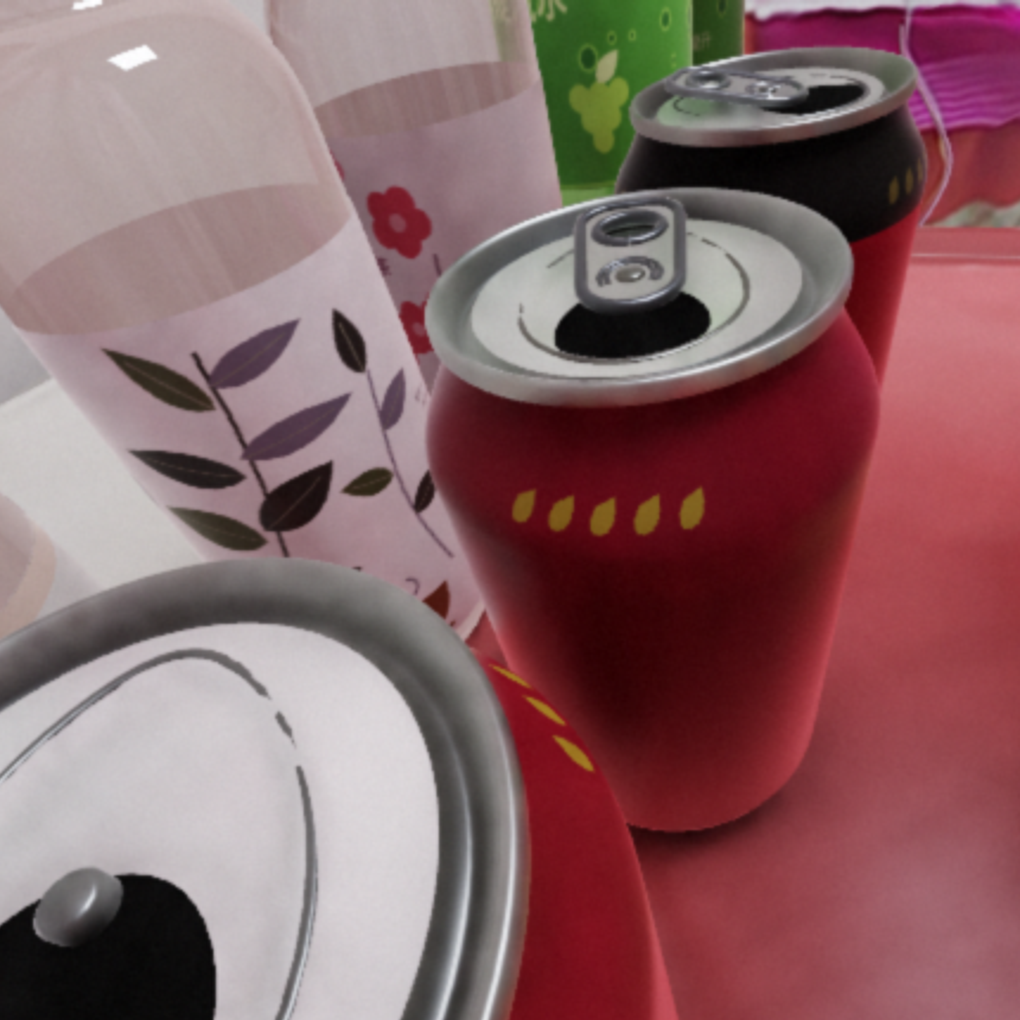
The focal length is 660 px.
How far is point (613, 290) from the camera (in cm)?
8.5
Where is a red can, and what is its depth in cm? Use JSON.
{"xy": [636, 421], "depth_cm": 7.2}
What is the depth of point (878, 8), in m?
0.84
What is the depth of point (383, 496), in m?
0.14
